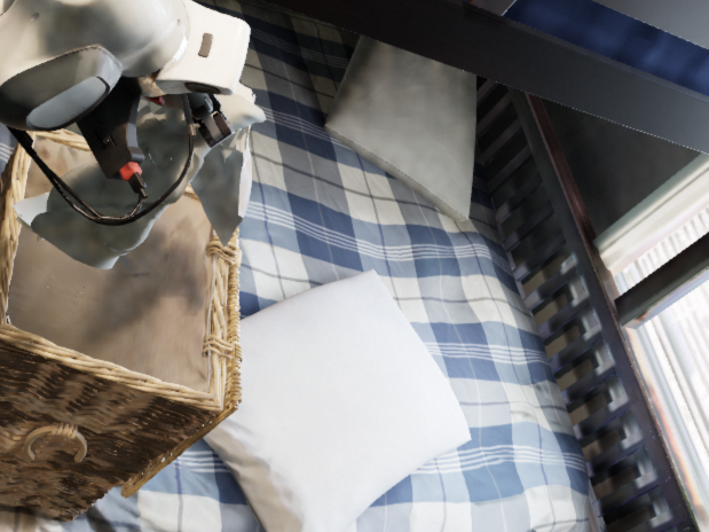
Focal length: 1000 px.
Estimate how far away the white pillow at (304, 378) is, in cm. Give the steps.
Actual span: about 43.8 cm
Opposite edges: (261, 310), (380, 495)
Span in the image = sqrt((380 - 261)^2 + (495 - 310)^2) = 220 px
Distance from the camera = focal length * actual span / span in the image = 1000 * 43.8 / 220 = 199.1 cm
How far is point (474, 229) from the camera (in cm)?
268.0
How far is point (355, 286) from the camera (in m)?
2.216
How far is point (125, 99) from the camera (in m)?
0.916
